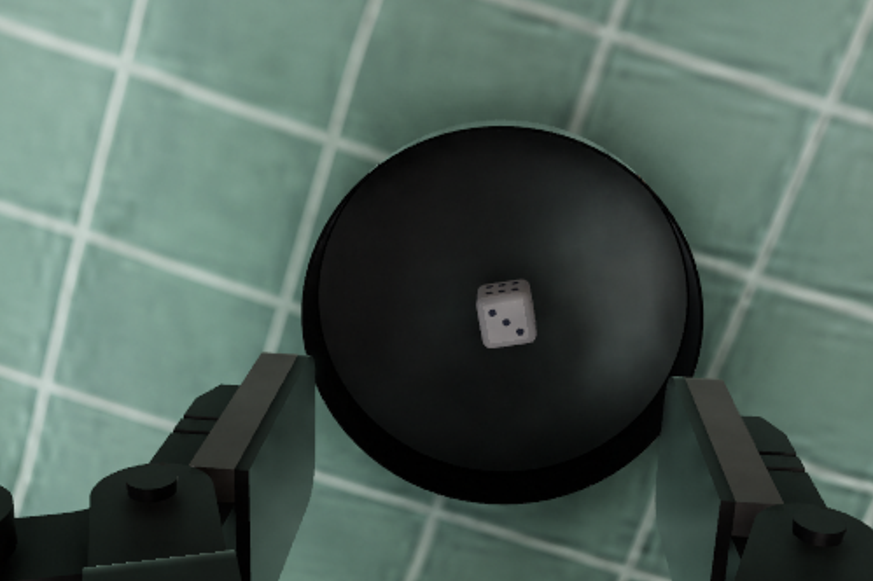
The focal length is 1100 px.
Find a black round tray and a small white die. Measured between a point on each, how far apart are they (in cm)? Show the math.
Black round tray: pixel (434, 399), depth: about 24.8 cm
Small white die: pixel (504, 326), depth: about 23.0 cm
Offset across the image: about 2.3 cm
Depth offset = 24.8 - 23.0 = 1.8 cm
Total distance = sqrt(offset across the image^2 + depth offset^2) = sqrt(2.3^2 + 1.8^2) = 2.9 cm
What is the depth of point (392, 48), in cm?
22.9
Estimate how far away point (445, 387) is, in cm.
24.7
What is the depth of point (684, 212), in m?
0.235
